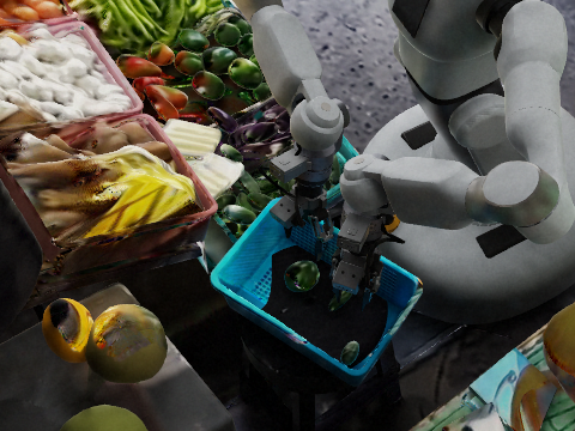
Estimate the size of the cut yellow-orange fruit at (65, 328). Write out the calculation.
Actual span ≈ 10.1 cm
Edges: (60, 357), (71, 299)
Span in pixels = √((71 − 60)² + (357 − 299)²) = 59 px
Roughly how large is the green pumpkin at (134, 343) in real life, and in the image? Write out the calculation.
Actual span ≈ 13.1 cm
Edges: (87, 343), (167, 343)
Span in pixels = 167 − 87 = 80 px
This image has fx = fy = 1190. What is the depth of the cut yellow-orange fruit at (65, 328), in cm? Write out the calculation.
Distance from the camera = focal length × actual span ÷ span in pixels = 1190 × 10.1 ÷ 59 = 203.7 cm
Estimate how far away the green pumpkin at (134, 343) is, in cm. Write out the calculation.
Distance from the camera = focal length × actual span ÷ span in pixels = 1190 × 13.1 ÷ 80 = 194.9 cm
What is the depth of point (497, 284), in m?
2.665
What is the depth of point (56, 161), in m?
2.243
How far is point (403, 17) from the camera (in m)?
2.113
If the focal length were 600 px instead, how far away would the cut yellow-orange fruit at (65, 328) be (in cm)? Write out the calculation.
Distance from the camera = focal length × actual span ÷ span in pixels = 600 × 10.1 ÷ 59 = 102.7 cm
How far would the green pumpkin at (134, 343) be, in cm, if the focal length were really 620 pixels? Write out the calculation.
Distance from the camera = focal length × actual span ÷ span in pixels = 620 × 13.1 ÷ 80 = 101.5 cm
